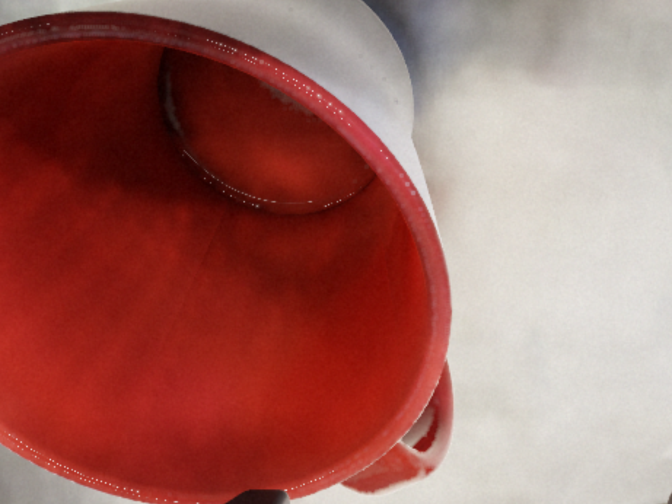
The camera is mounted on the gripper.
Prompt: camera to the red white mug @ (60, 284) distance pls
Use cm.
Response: 16.1

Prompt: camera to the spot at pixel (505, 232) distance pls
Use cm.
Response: 22.6

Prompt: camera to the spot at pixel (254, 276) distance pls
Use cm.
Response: 19.4

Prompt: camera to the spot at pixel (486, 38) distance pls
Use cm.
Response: 19.9

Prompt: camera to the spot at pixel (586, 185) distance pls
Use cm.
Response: 21.6

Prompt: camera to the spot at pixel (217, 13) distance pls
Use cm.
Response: 11.1

